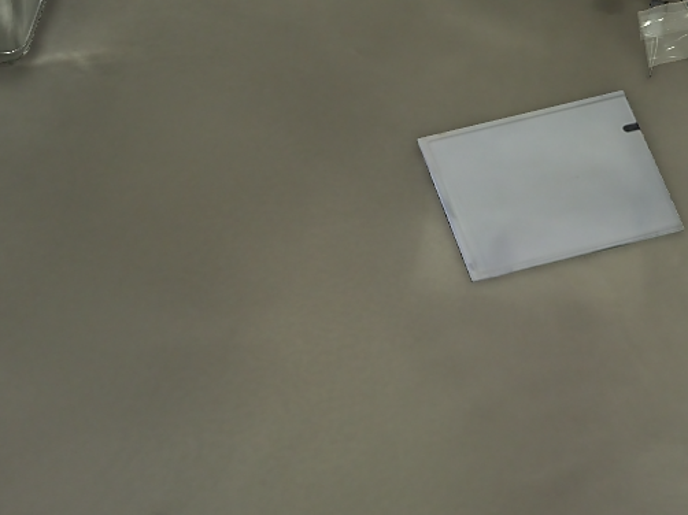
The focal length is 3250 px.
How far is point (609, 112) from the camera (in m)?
3.013
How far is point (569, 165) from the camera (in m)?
2.976
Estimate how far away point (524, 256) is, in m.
2.912
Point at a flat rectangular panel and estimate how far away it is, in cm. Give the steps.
Location: (603, 185)
Edge pixels: (444, 211), (653, 159)
Size in the image = sqrt((653 - 444)^2 + (211 - 159)^2) = 215 px
Real size: about 20.1 cm
Depth = focal length * real size / size in the image = 3250 * 20.1 / 215 = 303.8 cm
